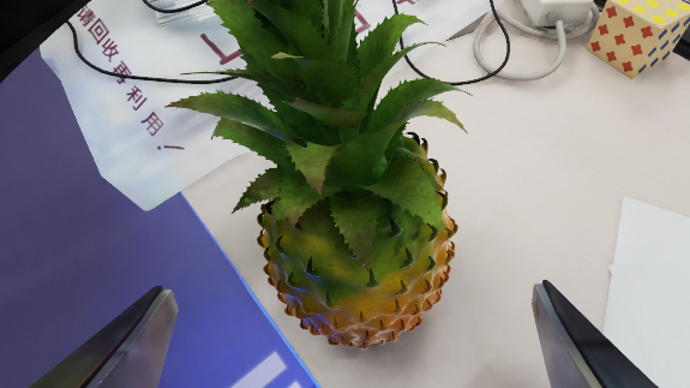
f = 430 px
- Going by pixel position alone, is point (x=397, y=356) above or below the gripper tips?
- Point (x=397, y=356) appears below the gripper tips in the picture.
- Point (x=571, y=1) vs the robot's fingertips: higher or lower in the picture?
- Point (x=571, y=1) is higher in the picture.
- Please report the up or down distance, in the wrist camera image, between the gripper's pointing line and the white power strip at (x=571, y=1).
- Jog 0.2 cm up.
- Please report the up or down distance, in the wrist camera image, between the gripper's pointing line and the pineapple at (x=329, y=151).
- Jog 2.6 cm up.
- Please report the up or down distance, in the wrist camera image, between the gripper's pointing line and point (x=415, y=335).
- Jog 13.8 cm down.
